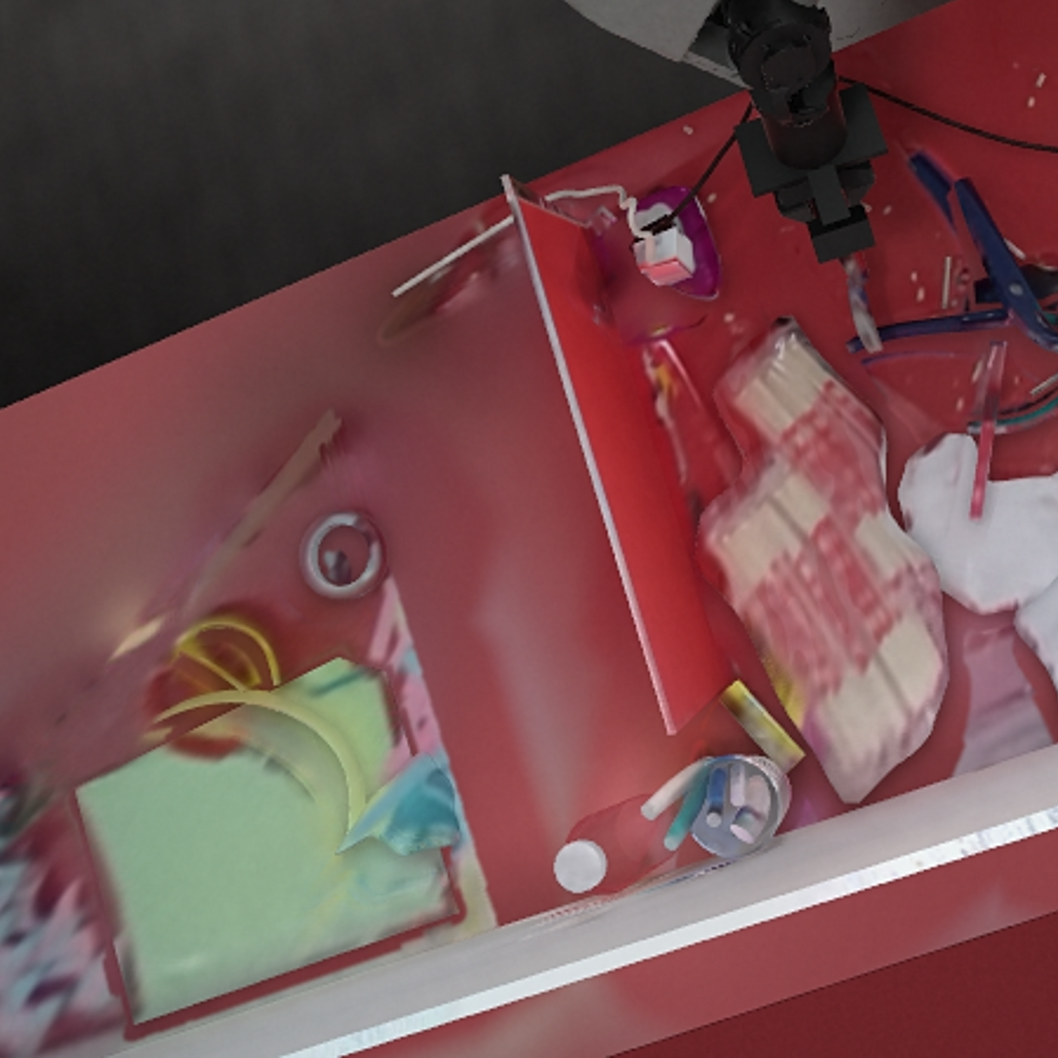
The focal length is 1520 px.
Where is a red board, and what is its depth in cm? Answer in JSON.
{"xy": [573, 258], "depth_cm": 124.3}
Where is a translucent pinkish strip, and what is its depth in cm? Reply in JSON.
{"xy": [995, 378], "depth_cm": 121.0}
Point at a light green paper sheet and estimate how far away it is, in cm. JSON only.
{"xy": [189, 832], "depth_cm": 132.5}
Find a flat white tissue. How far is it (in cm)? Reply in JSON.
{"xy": [1019, 540], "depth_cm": 119.3}
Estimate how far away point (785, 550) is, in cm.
121.3
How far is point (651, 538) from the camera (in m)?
1.195
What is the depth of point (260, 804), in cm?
131.4
